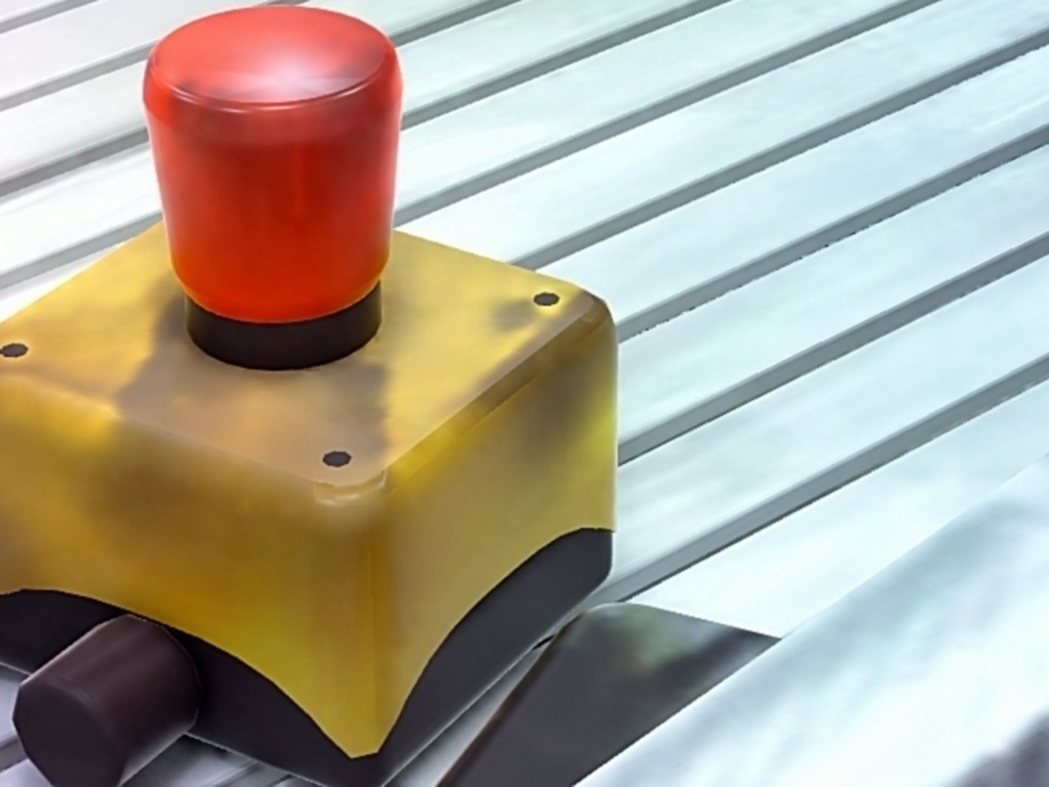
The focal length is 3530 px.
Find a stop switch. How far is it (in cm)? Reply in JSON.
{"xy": [235, 474], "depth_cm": 48.3}
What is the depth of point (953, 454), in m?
0.588
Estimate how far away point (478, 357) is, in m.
0.509
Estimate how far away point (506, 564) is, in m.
0.515
